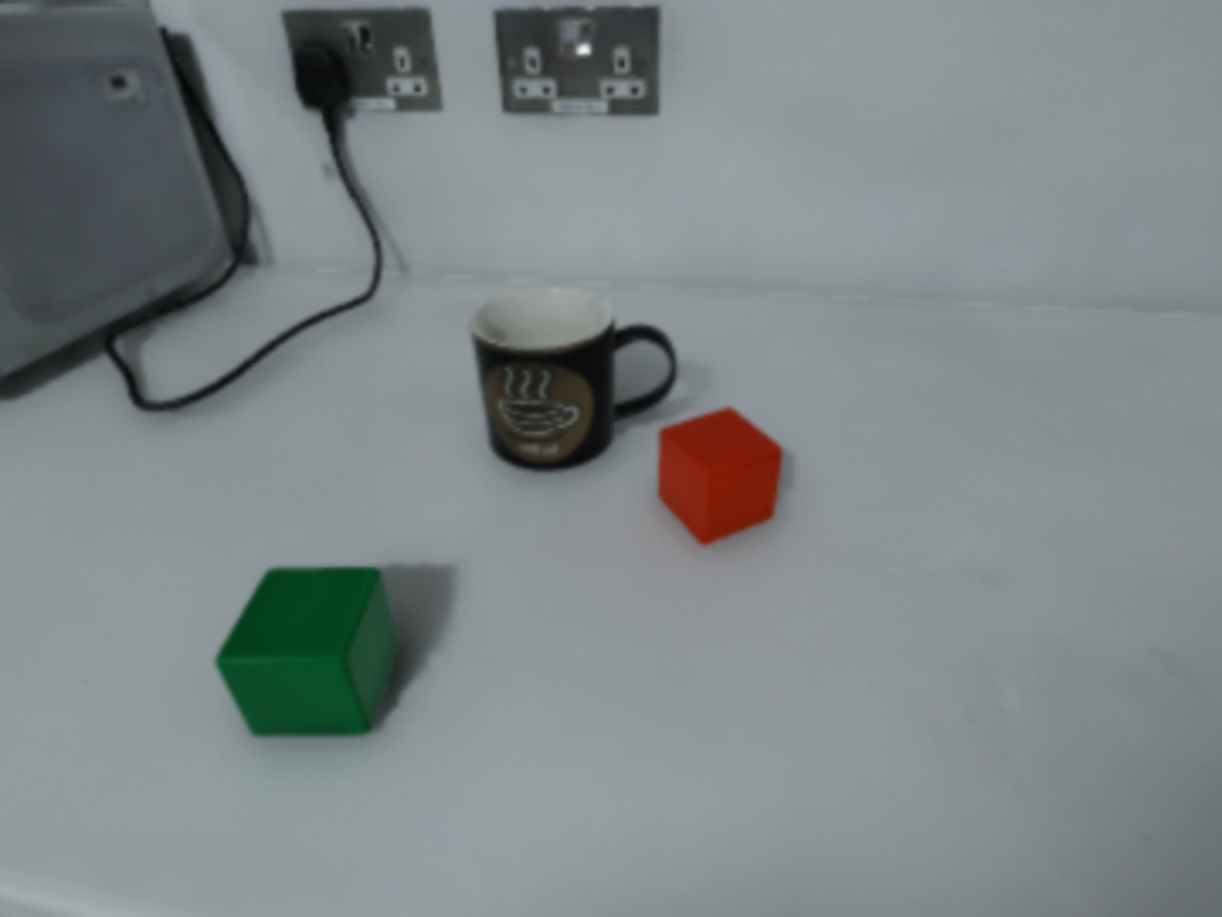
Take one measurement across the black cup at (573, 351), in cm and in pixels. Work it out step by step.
Real size ~ 11.9 cm
Edges: (563, 288), (592, 461)
Size in the image = sqrt((592 - 563)**2 + (461 - 288)**2) = 175 px
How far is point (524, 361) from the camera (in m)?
0.39
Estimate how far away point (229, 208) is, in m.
0.74
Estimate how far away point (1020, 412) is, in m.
0.48
